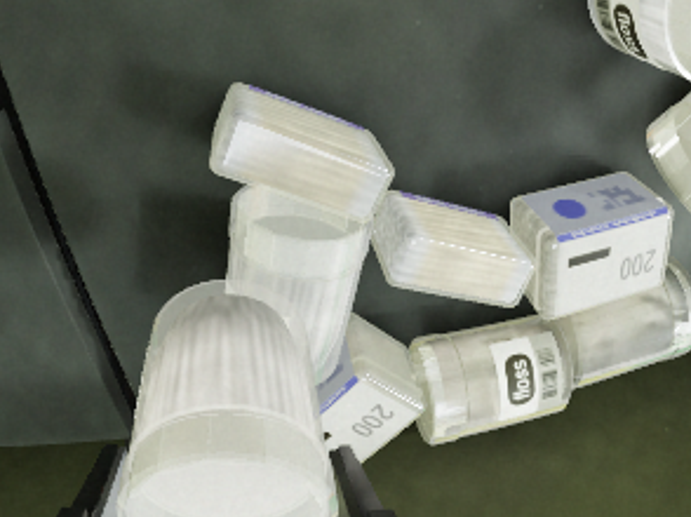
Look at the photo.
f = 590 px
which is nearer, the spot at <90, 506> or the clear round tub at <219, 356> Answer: The spot at <90, 506>
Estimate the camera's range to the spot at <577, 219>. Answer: 0.275m
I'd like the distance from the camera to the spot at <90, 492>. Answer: 0.140m
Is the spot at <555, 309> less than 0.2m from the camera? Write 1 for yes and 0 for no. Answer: 0
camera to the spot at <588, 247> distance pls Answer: 0.270m
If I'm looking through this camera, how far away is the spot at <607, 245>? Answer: 0.271m
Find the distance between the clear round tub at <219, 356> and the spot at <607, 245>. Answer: 0.197m
